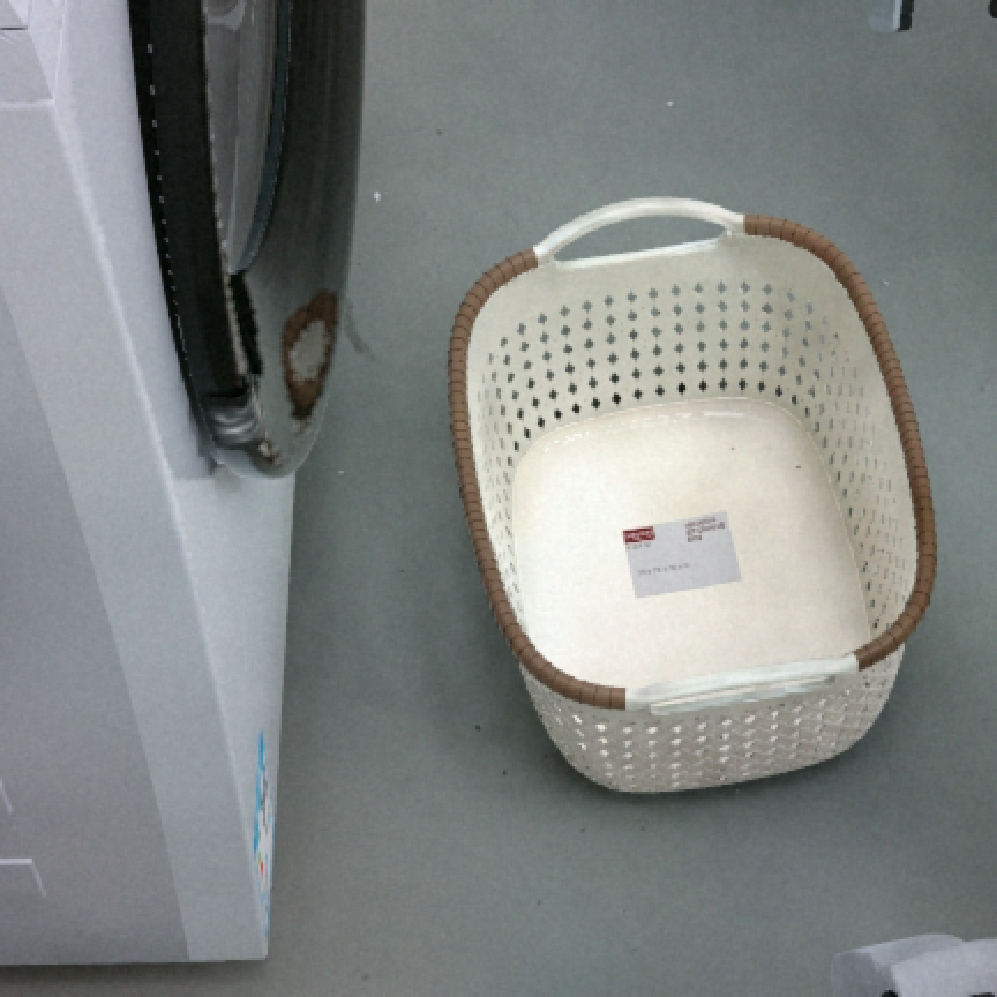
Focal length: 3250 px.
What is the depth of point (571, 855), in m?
1.73
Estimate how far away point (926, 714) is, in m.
1.77
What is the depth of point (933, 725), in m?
1.77
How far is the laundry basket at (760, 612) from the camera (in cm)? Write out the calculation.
Real size: about 23.8 cm
Edges: (471, 538), (920, 438)
Apparent size = sqrt((920 - 471)^2 + (538 - 438)^2) = 460 px
Depth = focal length * real size / apparent size = 3250 * 23.8 / 460 = 168.2 cm
